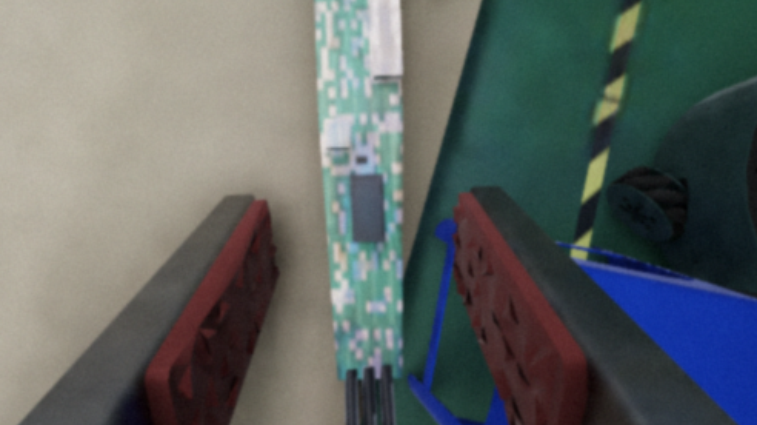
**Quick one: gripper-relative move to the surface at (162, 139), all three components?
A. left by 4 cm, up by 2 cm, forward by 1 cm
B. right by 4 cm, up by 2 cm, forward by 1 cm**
A.

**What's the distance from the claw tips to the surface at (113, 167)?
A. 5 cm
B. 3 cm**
A.

